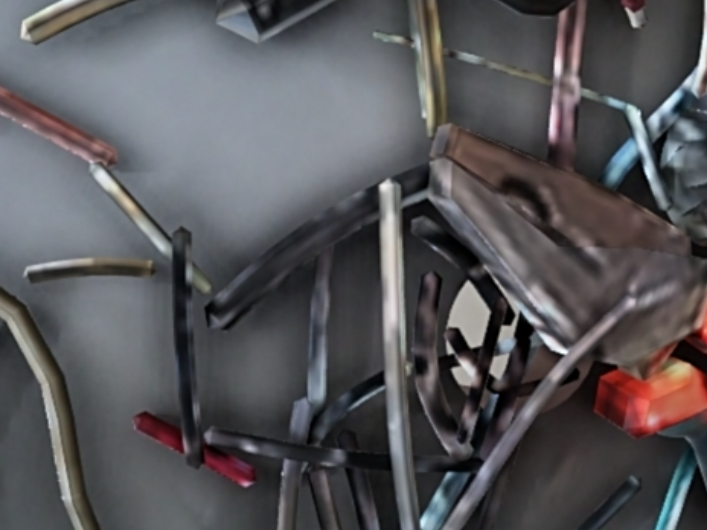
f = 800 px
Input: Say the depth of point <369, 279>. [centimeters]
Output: 16.2 cm
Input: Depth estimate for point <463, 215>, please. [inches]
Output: 5.8 in
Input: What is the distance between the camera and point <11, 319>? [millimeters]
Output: 137 mm
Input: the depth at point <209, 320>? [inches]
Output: 5.9 in
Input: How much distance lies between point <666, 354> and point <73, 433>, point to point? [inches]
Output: 4.8 in
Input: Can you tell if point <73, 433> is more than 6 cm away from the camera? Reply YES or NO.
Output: YES
